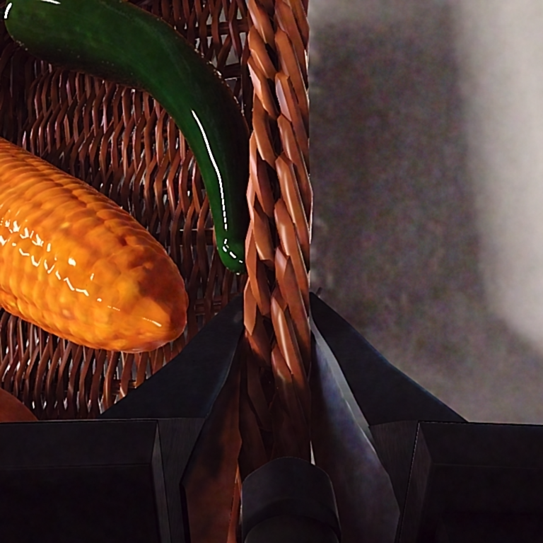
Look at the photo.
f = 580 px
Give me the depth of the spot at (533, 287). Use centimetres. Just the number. 16.0
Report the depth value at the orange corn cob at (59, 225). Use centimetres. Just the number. 15.1
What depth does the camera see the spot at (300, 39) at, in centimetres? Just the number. 12.5
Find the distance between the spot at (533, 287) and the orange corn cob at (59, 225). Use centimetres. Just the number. 12.9
